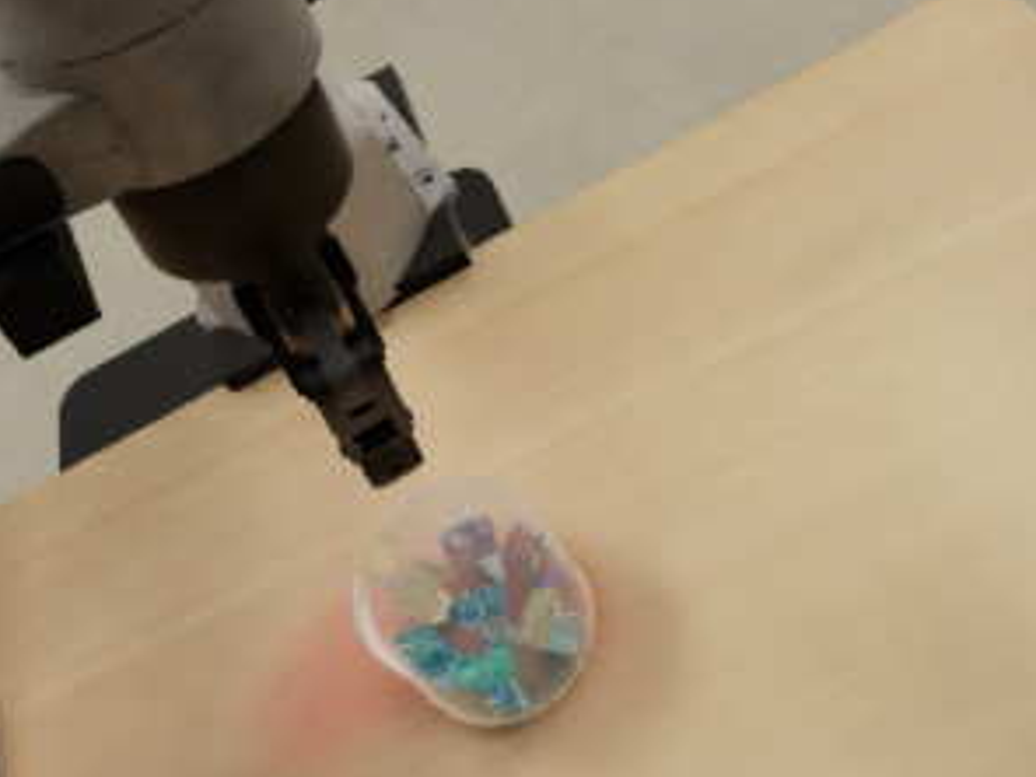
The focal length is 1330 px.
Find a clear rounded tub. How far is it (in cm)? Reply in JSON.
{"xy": [565, 663], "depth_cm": 59.2}
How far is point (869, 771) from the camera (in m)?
0.522
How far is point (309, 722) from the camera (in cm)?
65.4
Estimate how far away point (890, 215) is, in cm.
68.0
